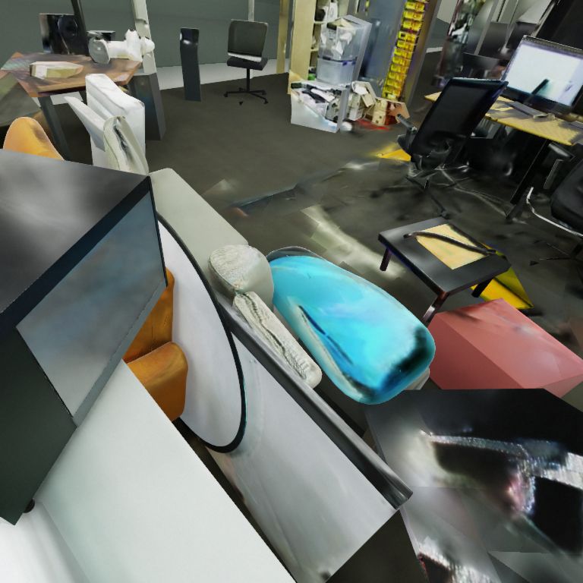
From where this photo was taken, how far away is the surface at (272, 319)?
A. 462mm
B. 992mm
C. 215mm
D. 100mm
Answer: B.
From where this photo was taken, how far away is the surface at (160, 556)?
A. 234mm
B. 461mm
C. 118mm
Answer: B.
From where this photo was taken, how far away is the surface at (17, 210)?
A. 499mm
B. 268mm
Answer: A.
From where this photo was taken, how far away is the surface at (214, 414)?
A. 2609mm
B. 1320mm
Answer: B.
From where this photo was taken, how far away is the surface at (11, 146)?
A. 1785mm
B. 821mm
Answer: A.
